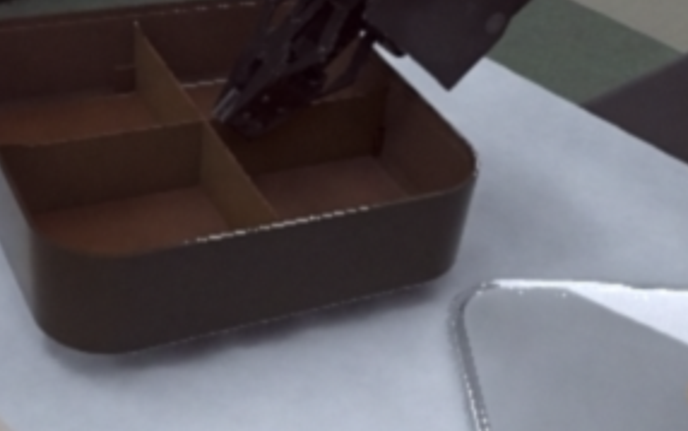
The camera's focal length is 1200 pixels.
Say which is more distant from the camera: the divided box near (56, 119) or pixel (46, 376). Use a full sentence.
As for the divided box near (56, 119) and pixel (46, 376), the farther away is the divided box near (56, 119).
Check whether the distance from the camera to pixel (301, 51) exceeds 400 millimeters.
yes
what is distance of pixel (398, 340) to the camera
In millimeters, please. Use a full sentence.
The depth at pixel (398, 340) is 675 millimeters.
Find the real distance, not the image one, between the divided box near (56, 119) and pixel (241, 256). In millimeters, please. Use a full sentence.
The vector from the divided box near (56, 119) to pixel (241, 256) has a length of 231 millimeters.
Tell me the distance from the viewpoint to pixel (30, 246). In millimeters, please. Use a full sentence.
The distance from the camera to pixel (30, 246) is 593 millimeters.
